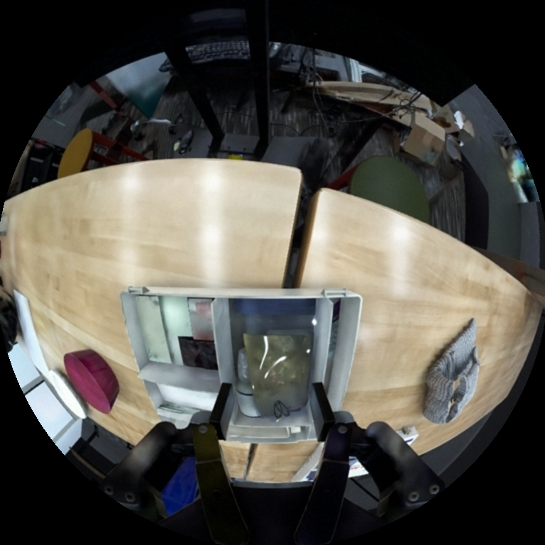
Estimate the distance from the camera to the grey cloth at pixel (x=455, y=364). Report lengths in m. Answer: 0.181 m
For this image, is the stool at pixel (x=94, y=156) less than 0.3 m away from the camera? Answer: no
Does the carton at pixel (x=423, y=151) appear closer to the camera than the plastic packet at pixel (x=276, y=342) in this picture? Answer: no
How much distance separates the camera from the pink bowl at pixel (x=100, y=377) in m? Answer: 0.168 m
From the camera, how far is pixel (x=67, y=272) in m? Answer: 0.182 m
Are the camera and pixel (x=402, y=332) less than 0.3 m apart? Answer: yes
